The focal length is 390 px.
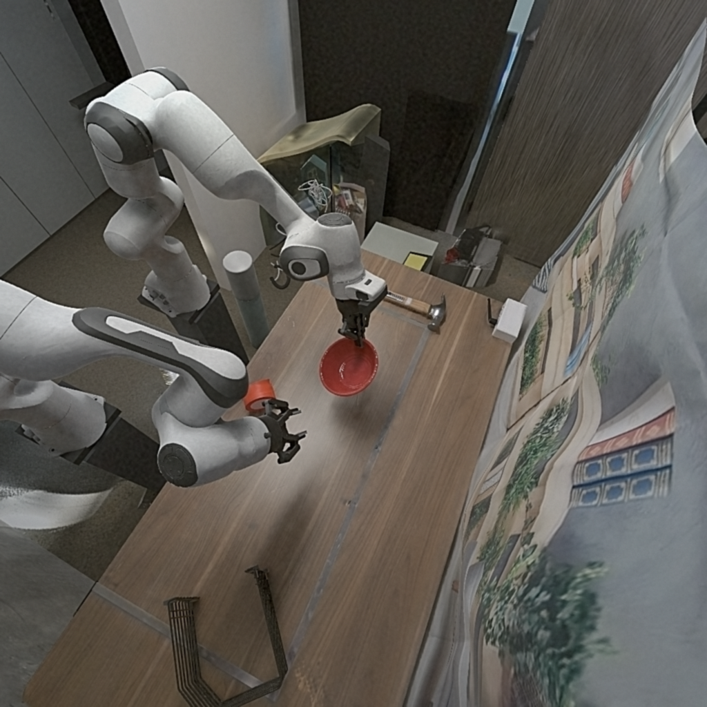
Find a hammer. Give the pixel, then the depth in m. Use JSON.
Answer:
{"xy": [433, 312], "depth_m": 1.297}

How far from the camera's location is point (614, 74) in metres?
1.683

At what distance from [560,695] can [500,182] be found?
8.058 feet

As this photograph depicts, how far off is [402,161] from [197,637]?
2447mm

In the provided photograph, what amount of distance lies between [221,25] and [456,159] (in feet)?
4.327

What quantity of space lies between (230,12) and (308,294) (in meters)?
1.263

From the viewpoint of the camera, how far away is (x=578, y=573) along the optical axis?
1.274 feet

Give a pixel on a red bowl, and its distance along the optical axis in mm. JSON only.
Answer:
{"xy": [356, 370], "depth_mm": 1049}

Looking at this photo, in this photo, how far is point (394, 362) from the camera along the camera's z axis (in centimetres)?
123.5

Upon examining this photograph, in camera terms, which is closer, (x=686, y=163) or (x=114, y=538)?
(x=686, y=163)

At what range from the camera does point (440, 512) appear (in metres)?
1.022

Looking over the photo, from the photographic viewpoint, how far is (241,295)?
70.32 inches

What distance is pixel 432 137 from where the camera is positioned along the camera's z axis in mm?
2193

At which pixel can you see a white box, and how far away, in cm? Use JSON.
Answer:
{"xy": [509, 313], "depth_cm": 128.5}

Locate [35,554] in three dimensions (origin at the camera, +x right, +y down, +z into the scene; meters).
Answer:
(-1.297, 0.818, 1.590)

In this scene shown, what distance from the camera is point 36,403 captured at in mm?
862

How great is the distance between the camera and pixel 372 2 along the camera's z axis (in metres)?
1.813

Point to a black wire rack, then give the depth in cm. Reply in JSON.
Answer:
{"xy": [278, 681], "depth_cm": 79.6}

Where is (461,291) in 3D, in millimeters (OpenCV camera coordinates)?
(383, -219, 1383)

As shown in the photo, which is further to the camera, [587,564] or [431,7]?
[431,7]

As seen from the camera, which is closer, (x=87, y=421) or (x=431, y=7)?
(x=87, y=421)

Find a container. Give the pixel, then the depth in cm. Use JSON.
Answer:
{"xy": [476, 264], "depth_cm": 238.3}
